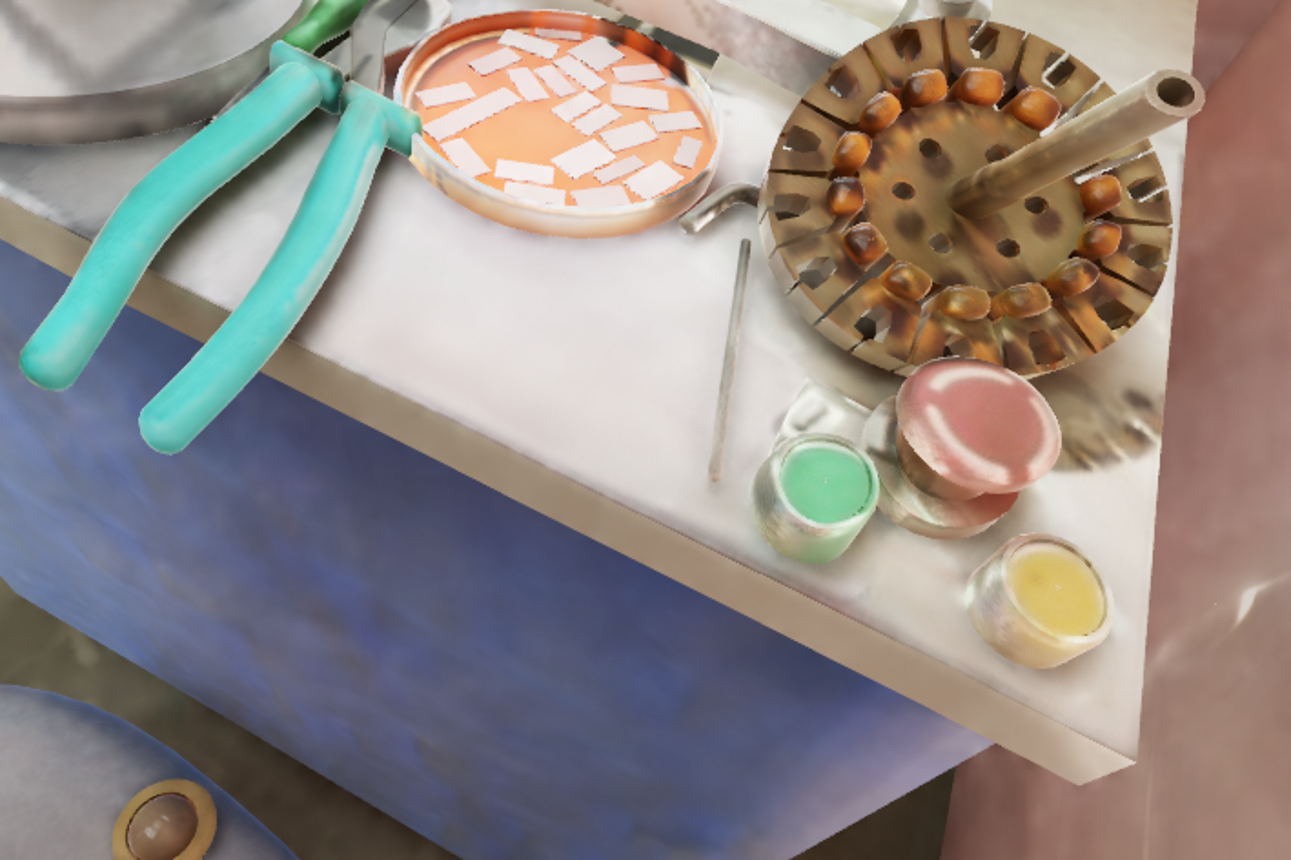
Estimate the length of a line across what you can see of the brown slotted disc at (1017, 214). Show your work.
Physical size: about 12.3 cm
Endpoints: (769, 158), (1170, 249)
Size in pixels = sqrt((1170 - 769)^2 + (249 - 158)^2) = 411 px
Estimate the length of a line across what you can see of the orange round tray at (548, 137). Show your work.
Physical size: about 11.0 cm
Endpoints: (395, 85), (719, 160)
Size in pixels = sqrt((719 - 395)^2 + (160 - 85)^2) = 333 px
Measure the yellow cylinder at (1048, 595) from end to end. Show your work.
Physical size: about 3.3 cm
Endpoints: (991, 648), (1091, 557)
Size in pixels = sqrt((1091 - 991)^2 + (648 - 557)^2) = 135 px
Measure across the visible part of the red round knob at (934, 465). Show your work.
Physical size: about 5.0 cm
Endpoints: (885, 515), (1023, 378)
Size in pixels = sqrt((1023 - 885)^2 + (515 - 378)^2) = 194 px
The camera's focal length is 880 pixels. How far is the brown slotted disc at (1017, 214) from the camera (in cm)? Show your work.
Depth = focal length * physical size / size in pixels = 880 * 12.3 / 411 = 26.3 cm
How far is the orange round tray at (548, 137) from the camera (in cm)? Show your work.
Depth = focal length * physical size / size in pixels = 880 * 11.0 / 333 = 29.1 cm
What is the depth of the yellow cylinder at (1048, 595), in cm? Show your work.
Depth = focal length * physical size / size in pixels = 880 * 3.3 / 135 = 21.5 cm
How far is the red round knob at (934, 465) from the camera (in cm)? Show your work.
Depth = focal length * physical size / size in pixels = 880 * 5.0 / 194 = 22.7 cm
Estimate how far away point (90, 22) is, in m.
0.25
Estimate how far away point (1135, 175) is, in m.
0.26
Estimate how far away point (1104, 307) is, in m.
0.27
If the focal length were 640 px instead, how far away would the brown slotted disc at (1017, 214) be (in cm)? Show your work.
Depth = focal length * physical size / size in pixels = 640 * 12.3 / 411 = 19.2 cm
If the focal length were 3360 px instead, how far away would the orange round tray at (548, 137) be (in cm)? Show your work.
Depth = focal length * physical size / size in pixels = 3360 * 11.0 / 333 = 111.0 cm
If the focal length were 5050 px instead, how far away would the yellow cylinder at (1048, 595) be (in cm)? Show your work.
Depth = focal length * physical size / size in pixels = 5050 * 3.3 / 135 = 123.4 cm
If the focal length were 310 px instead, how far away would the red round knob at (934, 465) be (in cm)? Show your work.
Depth = focal length * physical size / size in pixels = 310 * 5.0 / 194 = 8.0 cm
